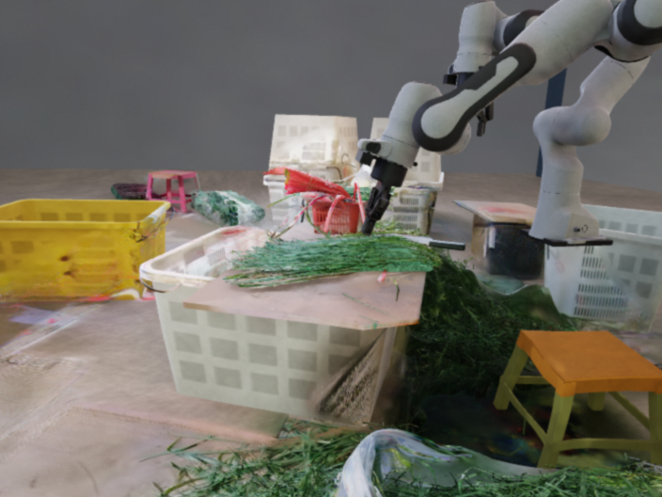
Q1. depth from camera for the orange stool at (608, 357)
A) 1012 mm B) 2033 mm
A1. A

Q2. camera to the yellow plastic crate at (108, 236) distance pls
A) 1743 mm B) 453 mm C) 889 mm
A2. A

Q3. Estimate the distance between the camera and pixel (309, 368).
A) 650 mm B) 1095 mm
A3. B

Q4. Along the viewing direction, how far away is pixel (372, 241)?
A) 1570 mm B) 1113 mm
A4. B

Q5. Pixel (588, 446) is how far from the camera?
A) 948 mm B) 1384 mm
A5. A

Q6. Need depth of pixel (586, 280) from the camera.
A) 1706 mm B) 803 mm
A6. A

